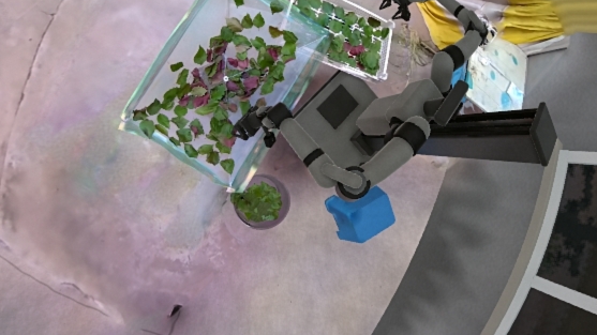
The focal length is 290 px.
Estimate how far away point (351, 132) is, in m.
1.477
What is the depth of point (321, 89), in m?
1.544
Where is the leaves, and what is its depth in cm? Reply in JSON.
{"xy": [258, 203], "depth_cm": 143.1}
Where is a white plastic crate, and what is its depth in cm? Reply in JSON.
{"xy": [371, 77], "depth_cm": 144.5}
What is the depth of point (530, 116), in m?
0.529
